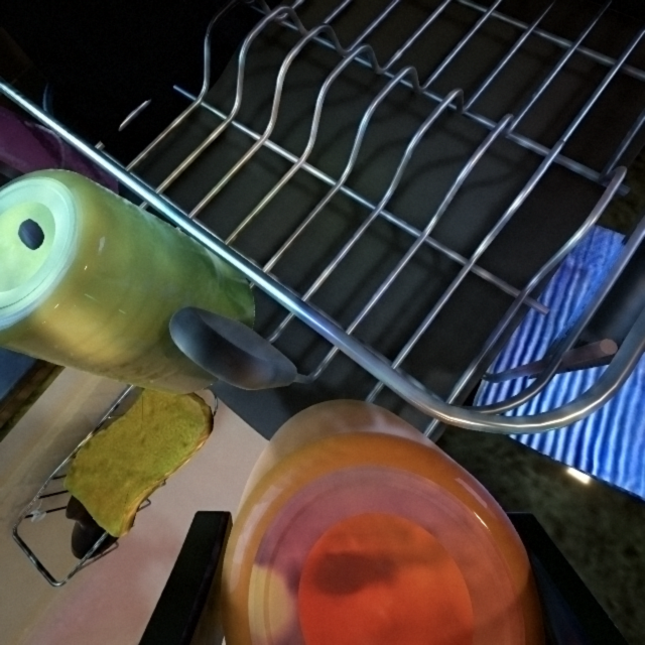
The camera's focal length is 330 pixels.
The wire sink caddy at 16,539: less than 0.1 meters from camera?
nope
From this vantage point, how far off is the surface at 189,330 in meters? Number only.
0.092
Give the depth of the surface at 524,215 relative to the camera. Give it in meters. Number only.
0.211
